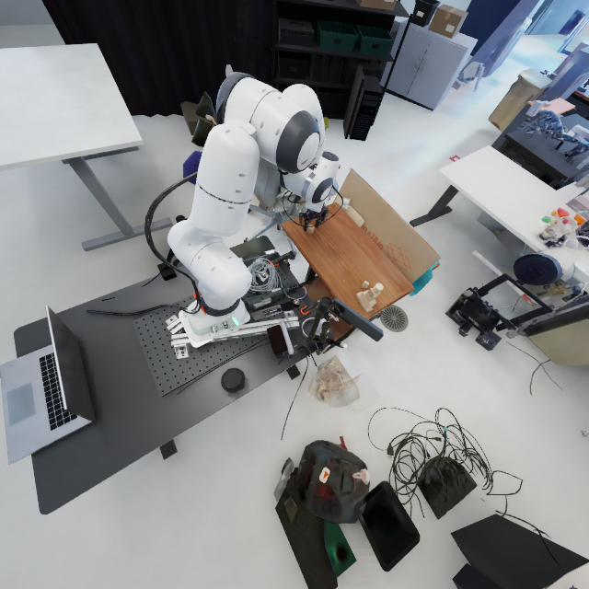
From the viewpoint of this photo, the cardboard backdrop near <406, 242> is 1048 millimetres away.
From the viewpoint of this photo, the laptop near <44, 418> is 714 millimetres away.
Along the camera's viewing axis, point <33, 415> is 714 millimetres out.
The estimated depth of point <465, 479> from the camera is 1355 millimetres.
A string stretched from point <308, 544> to the laptop near <44, 418> would measure 1256 millimetres.
The distance of point <33, 415> from the cardboard backdrop near <406, 242> is about 1452 millimetres.
